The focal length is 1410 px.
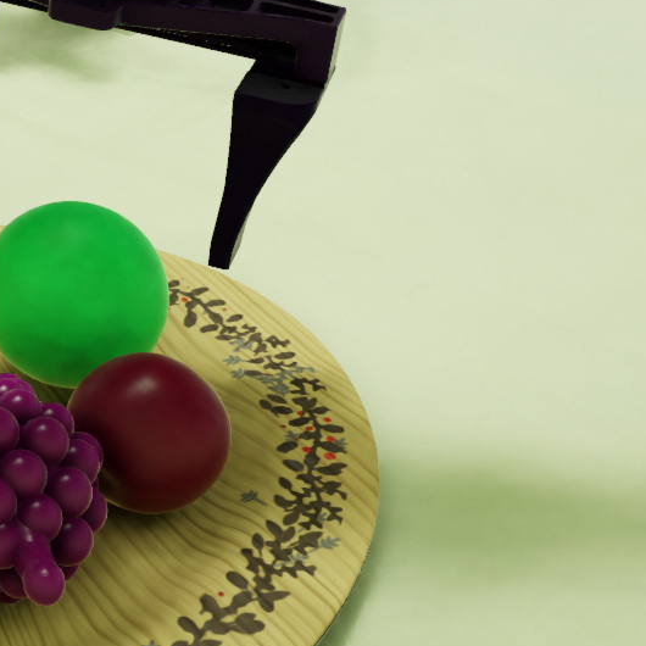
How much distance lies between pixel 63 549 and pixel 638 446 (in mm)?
213

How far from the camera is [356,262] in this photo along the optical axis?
60.5cm

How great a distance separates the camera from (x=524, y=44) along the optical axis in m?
0.83

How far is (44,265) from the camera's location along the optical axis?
1.524 ft

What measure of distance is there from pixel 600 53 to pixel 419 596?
479 mm

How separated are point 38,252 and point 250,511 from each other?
0.11 metres

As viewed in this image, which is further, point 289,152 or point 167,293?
point 289,152

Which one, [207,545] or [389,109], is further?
[389,109]

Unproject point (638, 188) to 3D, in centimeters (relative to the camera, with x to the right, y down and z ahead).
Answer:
(14.9, -6.4, 67.6)

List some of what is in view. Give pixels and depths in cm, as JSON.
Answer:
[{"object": "dark red round fruit", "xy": [178, 449], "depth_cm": 42.5}, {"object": "green pear", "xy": [106, 299], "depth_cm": 46.8}]

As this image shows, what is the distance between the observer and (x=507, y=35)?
2.777ft

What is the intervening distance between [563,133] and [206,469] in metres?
0.36

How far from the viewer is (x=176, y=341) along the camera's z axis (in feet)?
1.74

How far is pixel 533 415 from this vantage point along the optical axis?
0.52m

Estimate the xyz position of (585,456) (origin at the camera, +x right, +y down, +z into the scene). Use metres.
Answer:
(0.090, 0.045, 0.497)

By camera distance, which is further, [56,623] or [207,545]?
[207,545]

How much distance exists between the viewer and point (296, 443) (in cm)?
47.2

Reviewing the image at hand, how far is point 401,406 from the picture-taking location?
0.52 m
